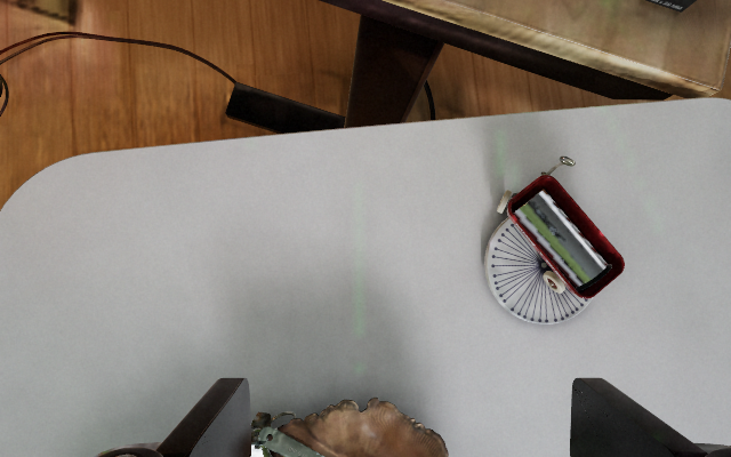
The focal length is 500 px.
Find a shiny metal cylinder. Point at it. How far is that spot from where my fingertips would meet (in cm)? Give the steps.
Where the fingertips would meet: pixel (407, 403), depth ≈ 12.3 cm
Shiny metal cylinder: pixel (567, 254), depth ≈ 38.8 cm
Forward = object depth − fingertip depth = 38.8 − 12.3 = 26.5 cm
Right of the fingertips ≈ 14.5 cm
Down from the fingertips ≈ -2.3 cm
Total distance = √(forward² + right² + down²) = √(26.5² + 14.5² + (-2.3)²) = 30.3 cm
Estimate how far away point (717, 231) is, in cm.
46.7
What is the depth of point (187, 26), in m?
1.221
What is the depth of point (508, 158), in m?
0.462
